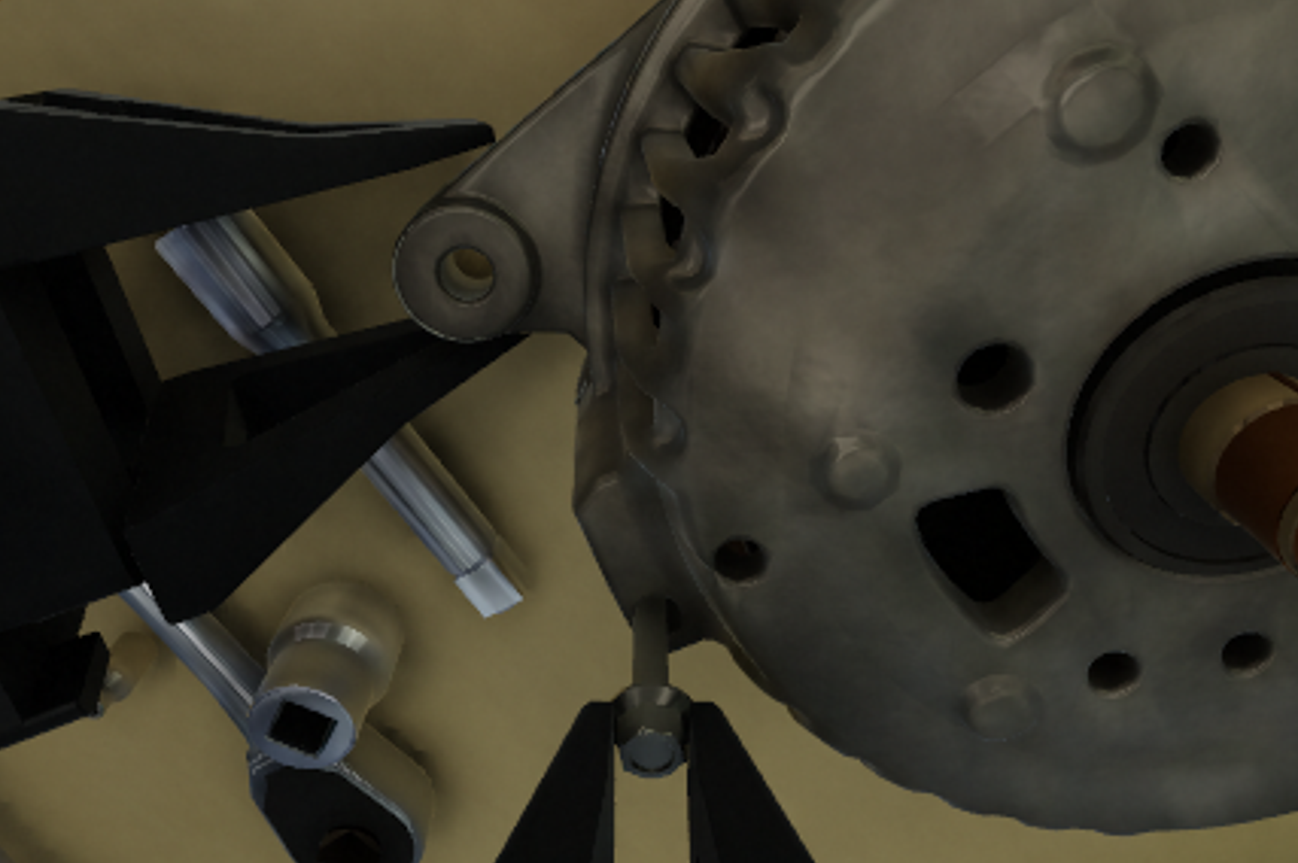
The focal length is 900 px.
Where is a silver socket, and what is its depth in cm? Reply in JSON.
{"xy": [302, 694], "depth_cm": 21.7}
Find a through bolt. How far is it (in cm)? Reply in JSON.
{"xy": [639, 718], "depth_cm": 9.6}
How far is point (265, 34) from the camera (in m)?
0.20
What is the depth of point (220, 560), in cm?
13.9
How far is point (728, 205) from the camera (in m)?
0.08
